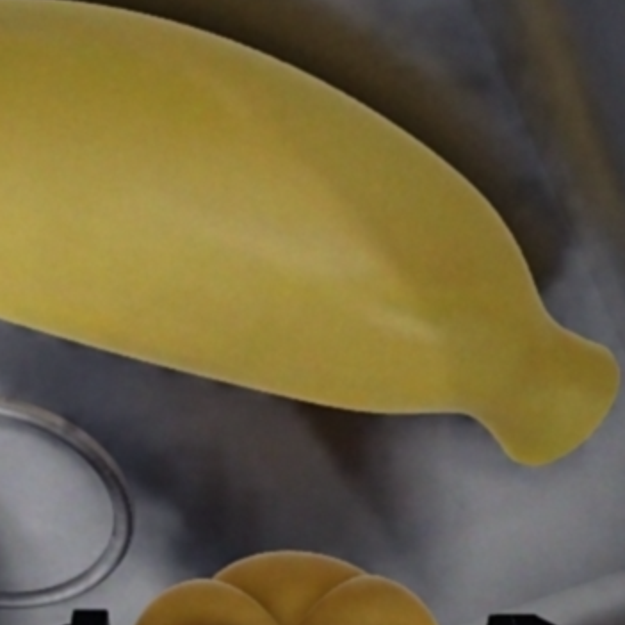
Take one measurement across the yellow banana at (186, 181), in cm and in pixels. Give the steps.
Actual span ≈ 3.1 cm
Edge pixels: (141, 359), (223, 37)
Span in pixels = √((223 − 141)² + (359 − 37)²) = 332 px
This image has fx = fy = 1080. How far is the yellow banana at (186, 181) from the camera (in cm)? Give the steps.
Distance = focal length × actual span ÷ span in pixels = 1080 × 3.1 ÷ 332 = 10.1 cm
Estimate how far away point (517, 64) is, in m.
0.117
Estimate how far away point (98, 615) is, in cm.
11.7
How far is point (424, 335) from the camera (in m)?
0.105
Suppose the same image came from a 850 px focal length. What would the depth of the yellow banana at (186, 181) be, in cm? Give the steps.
Distance = focal length × actual span ÷ span in pixels = 850 × 3.1 ÷ 332 = 7.9 cm
